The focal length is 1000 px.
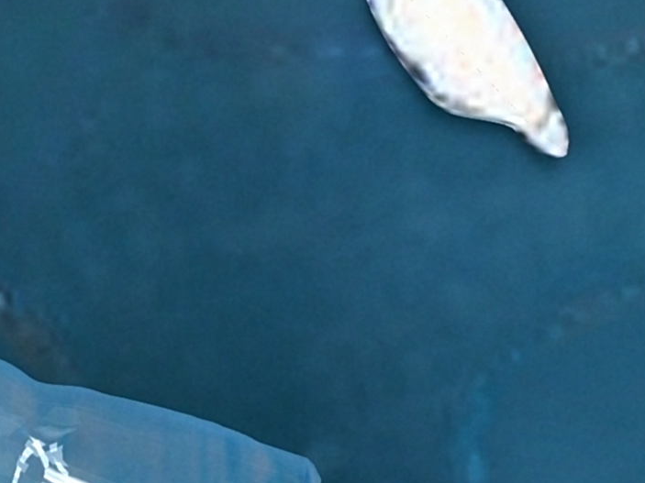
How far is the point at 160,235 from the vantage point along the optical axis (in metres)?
0.322

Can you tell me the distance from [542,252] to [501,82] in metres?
0.058

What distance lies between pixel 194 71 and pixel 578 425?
0.558 ft

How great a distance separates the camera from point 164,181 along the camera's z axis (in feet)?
1.053

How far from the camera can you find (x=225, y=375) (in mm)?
324

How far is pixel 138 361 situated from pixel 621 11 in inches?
7.59

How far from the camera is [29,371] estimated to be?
322mm

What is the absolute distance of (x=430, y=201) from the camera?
32.4 centimetres

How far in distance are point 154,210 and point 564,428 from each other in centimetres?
15.2

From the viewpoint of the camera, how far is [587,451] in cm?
32.8

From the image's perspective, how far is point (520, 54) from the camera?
309 mm

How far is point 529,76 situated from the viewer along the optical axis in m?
0.309

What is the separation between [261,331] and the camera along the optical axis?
0.323 meters

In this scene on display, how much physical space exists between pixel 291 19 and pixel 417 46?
4.2cm

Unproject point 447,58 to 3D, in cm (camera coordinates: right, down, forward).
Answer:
(3.8, -5.6, 30.8)

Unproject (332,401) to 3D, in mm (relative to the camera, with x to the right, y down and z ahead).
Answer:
(3, 52, 325)

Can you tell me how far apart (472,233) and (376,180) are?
36 millimetres

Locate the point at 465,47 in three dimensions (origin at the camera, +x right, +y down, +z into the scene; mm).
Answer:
(44, -60, 308)
